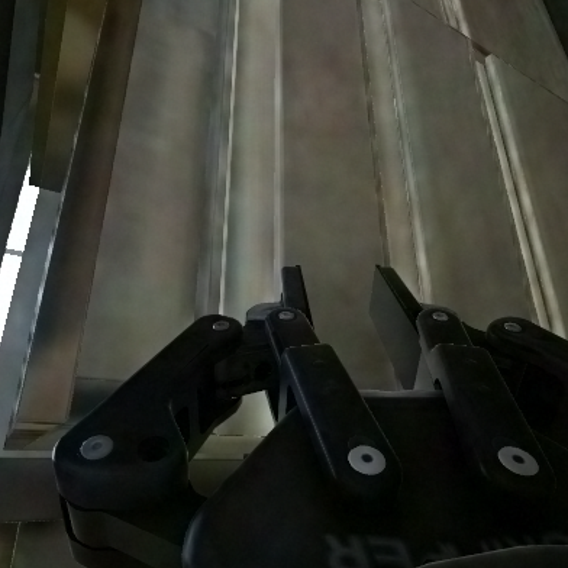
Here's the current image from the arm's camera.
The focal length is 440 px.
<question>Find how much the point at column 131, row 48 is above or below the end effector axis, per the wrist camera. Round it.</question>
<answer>9 cm up</answer>
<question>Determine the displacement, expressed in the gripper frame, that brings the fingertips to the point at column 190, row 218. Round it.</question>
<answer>7 cm to the left, then 1 cm up, then 7 cm forward</answer>
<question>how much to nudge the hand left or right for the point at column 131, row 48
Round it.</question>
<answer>10 cm to the left</answer>
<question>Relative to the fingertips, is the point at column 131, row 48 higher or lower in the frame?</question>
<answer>higher</answer>
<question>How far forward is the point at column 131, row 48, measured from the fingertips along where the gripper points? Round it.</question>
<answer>approximately 10 cm</answer>
